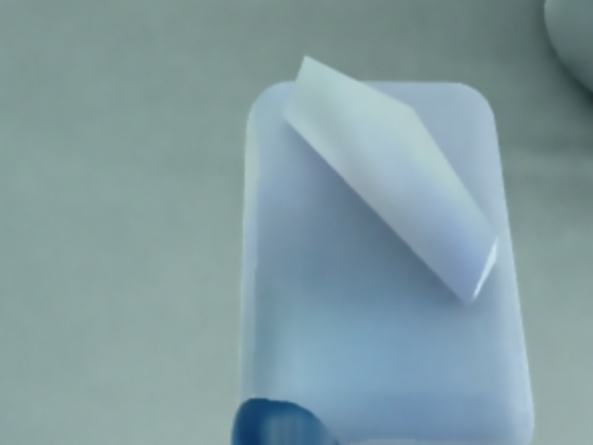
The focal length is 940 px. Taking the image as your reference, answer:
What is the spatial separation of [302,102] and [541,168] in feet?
0.690

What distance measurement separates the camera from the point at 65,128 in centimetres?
34.4

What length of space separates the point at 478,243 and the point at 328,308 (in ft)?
0.083

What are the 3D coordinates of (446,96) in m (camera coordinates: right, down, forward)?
(0.026, -0.022, 0.167)

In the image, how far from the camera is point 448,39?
0.383 metres

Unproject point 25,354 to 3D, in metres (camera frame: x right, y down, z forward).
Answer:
(-0.084, 0.041, 0.288)

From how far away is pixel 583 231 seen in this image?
330 mm

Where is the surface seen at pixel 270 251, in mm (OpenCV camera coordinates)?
(-4, 5, 149)

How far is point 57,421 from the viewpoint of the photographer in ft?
0.903

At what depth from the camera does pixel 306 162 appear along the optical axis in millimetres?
158

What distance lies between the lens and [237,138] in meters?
0.346

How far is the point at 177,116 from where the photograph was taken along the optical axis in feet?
1.150

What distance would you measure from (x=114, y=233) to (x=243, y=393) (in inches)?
7.35

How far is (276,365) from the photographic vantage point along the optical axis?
13.8cm

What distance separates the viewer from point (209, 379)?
0.941 feet

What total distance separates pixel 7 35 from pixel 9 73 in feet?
0.069
